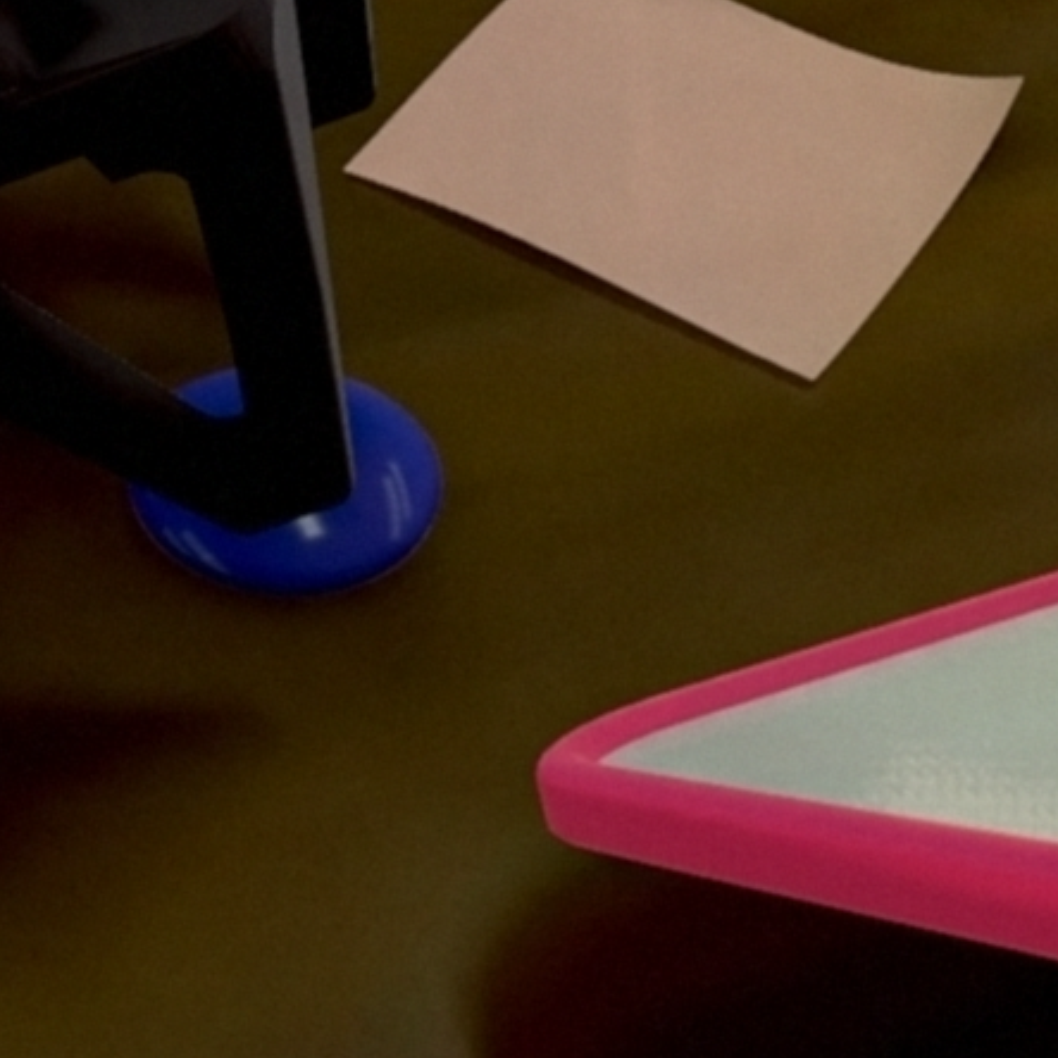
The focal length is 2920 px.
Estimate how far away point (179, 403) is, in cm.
30.9
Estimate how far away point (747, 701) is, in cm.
32.2
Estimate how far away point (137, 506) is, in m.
0.359
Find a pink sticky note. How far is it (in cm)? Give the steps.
Pixel: (751, 170)
Opposite edges: (474, 29), (928, 233)
Size in pixels = √((928 − 474)² + (233 − 29)²) = 498 px
Physical size ≈ 7.5 cm
Depth = focal length × physical size / size in pixels = 2920 × 7.5 / 498 = 44.0 cm
